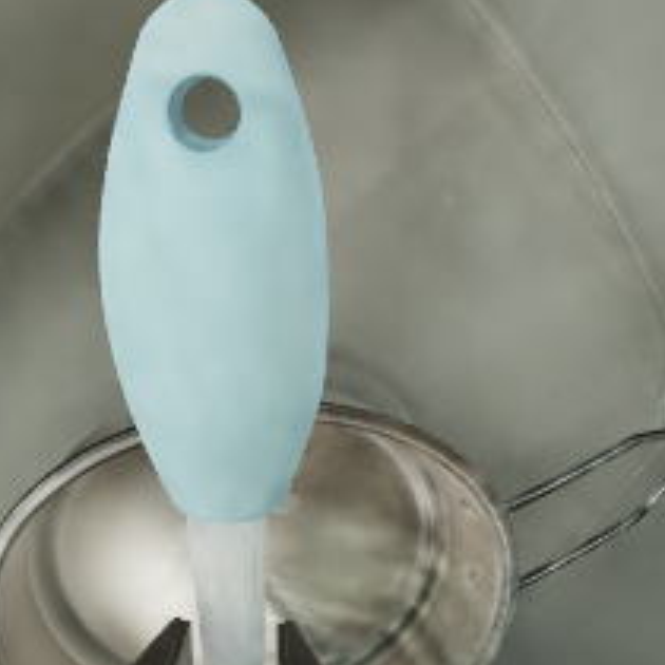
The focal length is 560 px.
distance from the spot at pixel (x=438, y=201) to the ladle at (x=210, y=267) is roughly 7 centimetres
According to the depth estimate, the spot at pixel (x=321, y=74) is 9 centimetres from the camera.
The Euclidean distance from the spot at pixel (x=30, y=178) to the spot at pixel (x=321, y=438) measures 7 centimetres.
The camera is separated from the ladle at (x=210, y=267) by 4 centimetres.
